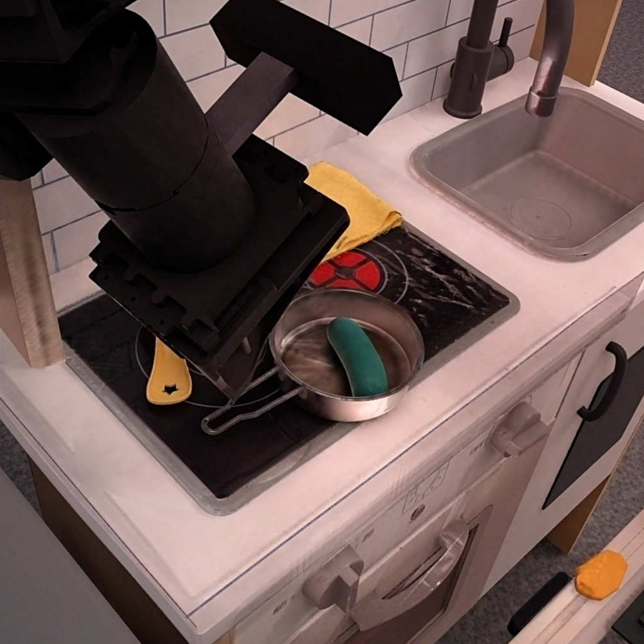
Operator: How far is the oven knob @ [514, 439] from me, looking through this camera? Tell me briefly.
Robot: Estimated at 60.9cm.
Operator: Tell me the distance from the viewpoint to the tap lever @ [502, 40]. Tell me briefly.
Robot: 79.6cm, roughly.
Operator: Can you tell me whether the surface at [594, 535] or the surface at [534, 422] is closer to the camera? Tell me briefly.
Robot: I'd say the surface at [534, 422].
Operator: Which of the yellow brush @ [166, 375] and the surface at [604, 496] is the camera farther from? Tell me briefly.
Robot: The farther one is the surface at [604, 496].
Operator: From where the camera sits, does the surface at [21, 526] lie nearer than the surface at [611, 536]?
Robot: yes
